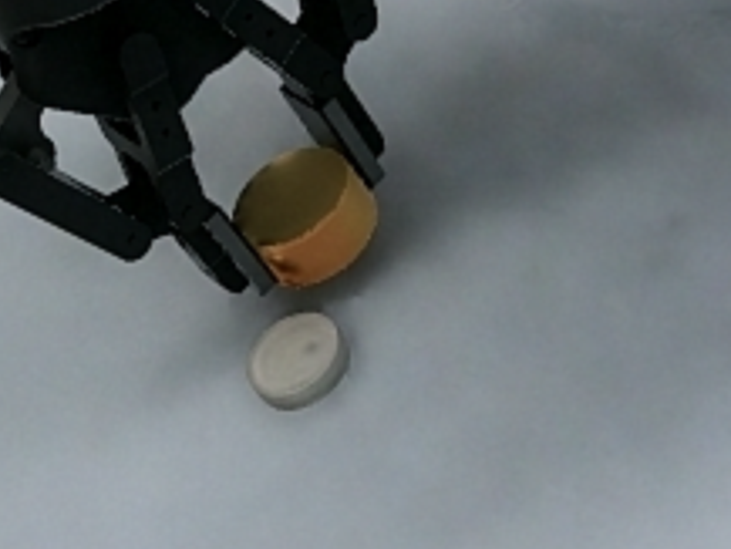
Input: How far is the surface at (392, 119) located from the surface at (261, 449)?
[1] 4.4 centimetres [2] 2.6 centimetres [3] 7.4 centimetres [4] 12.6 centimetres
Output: 4
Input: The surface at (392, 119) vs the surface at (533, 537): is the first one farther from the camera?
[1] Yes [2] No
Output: 1
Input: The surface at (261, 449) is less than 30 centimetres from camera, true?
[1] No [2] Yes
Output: 1
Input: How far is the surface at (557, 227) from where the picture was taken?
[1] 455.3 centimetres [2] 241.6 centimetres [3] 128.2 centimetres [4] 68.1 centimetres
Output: 4
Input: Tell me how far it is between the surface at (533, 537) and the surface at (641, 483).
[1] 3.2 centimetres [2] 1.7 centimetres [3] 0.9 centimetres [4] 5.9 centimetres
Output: 1
